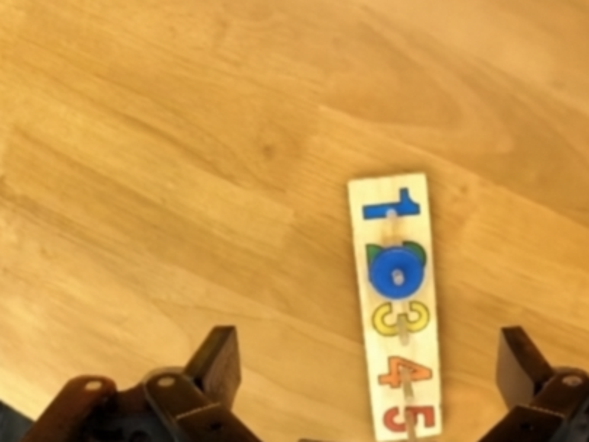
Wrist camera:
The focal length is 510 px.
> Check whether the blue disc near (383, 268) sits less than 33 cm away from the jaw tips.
Yes.
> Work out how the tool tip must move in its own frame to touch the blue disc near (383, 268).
1.1 cm to the right, then 2.7 cm down, then 17.4 cm forward.
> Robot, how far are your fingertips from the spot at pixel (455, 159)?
21.2 cm.
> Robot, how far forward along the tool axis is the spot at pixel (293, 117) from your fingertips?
19.3 cm.
